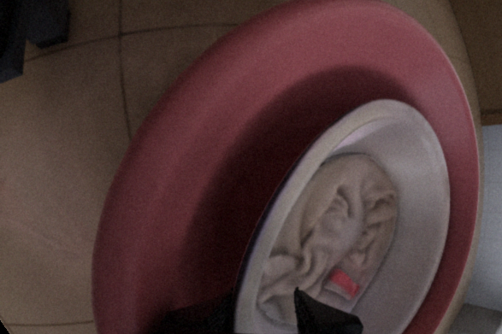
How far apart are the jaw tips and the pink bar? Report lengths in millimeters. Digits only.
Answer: 176
